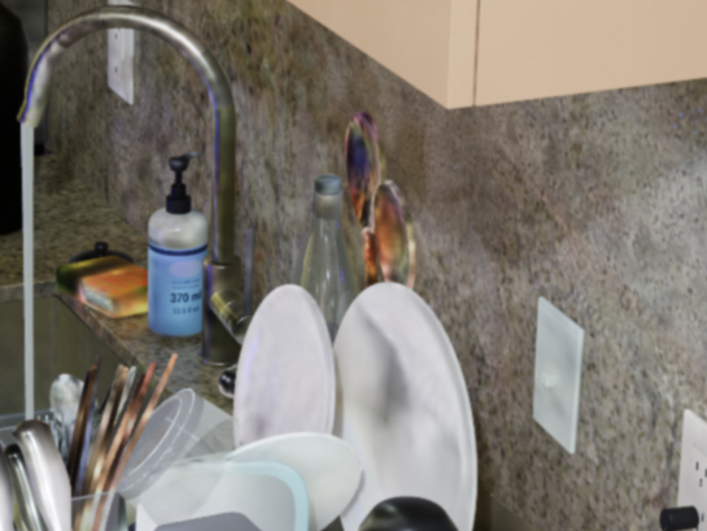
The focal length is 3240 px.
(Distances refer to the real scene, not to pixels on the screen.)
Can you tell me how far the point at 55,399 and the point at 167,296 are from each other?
699 millimetres

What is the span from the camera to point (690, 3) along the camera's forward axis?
2144 millimetres

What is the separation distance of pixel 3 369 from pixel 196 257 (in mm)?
306

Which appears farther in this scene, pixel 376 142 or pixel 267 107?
pixel 267 107

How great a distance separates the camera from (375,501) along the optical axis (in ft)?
8.924

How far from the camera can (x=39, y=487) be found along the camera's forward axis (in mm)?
2287

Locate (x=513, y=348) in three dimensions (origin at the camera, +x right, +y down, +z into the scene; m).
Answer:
(0.134, 0.070, 2.734)

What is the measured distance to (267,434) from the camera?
9.187 ft

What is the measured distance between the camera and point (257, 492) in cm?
260.5

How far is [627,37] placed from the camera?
6.994ft

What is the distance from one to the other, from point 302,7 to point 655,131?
0.330 m

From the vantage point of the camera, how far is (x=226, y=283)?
316.3 centimetres

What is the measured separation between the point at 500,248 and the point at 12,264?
855 mm

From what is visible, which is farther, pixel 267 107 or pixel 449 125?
pixel 267 107

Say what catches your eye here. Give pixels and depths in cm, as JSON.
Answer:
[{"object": "faucet", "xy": [191, 47], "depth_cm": 309.5}, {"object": "soap bottle", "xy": [173, 251], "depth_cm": 321.7}]

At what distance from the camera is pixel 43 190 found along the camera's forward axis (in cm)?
364.9

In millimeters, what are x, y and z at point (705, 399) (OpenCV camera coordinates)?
(265, 101, 2448)
